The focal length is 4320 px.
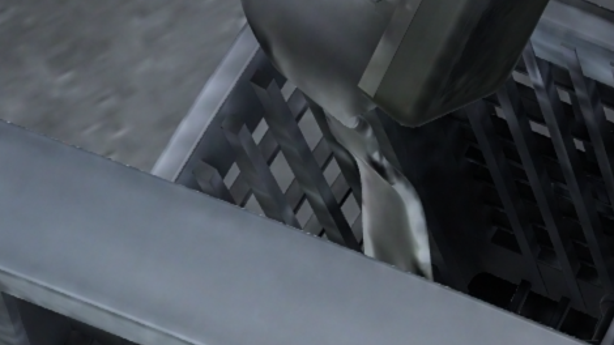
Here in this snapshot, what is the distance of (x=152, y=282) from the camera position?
18.12 inches

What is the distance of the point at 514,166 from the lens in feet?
2.085

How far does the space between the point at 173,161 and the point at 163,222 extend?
10.3 cm

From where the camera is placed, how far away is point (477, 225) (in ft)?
2.165

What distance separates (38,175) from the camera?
0.470m

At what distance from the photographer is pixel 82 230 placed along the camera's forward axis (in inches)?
18.32

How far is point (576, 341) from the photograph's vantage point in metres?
0.445

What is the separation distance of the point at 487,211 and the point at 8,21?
98mm

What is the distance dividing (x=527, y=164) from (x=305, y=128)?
0.268 feet

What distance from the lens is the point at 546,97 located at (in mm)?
589

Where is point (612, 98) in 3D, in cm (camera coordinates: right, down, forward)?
(4.1, -1.0, 58.7)

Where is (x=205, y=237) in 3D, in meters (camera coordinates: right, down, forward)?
(-0.011, 0.007, 0.461)

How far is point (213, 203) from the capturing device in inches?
18.19

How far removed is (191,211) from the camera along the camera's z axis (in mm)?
462

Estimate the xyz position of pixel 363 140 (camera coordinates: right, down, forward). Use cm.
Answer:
(0.7, -0.4, 50.7)
